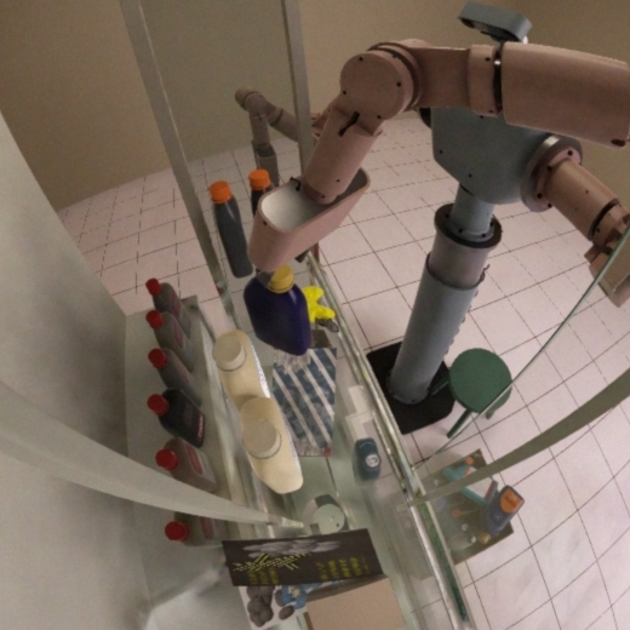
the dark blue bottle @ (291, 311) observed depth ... 0.567 m
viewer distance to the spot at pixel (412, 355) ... 1.209 m
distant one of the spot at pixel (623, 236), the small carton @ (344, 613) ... The small carton @ (344, 613)
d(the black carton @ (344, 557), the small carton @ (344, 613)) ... 0.080 m
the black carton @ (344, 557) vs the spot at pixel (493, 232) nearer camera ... The black carton @ (344, 557)
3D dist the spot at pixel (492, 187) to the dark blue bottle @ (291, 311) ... 0.448 m
